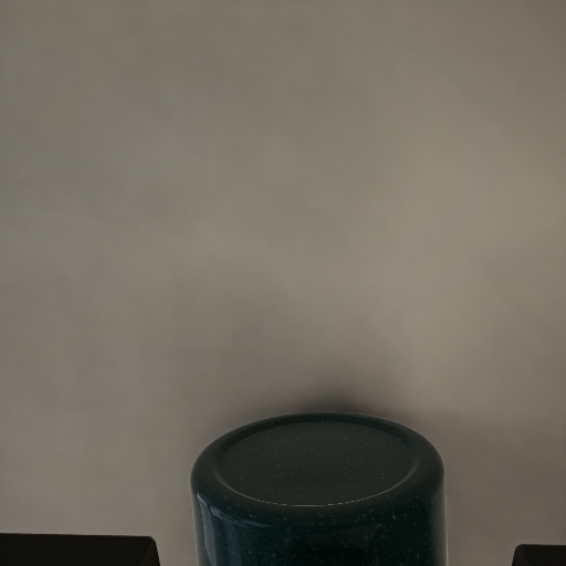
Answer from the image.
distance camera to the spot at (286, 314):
24 centimeters.
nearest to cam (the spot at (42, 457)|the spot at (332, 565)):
The spot at (332, 565).
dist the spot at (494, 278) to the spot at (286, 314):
10 centimeters.
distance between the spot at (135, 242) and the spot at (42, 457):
12 centimeters.
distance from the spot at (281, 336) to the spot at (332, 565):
12 centimeters.
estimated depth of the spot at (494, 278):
23 centimeters.
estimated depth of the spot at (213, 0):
23 centimeters.
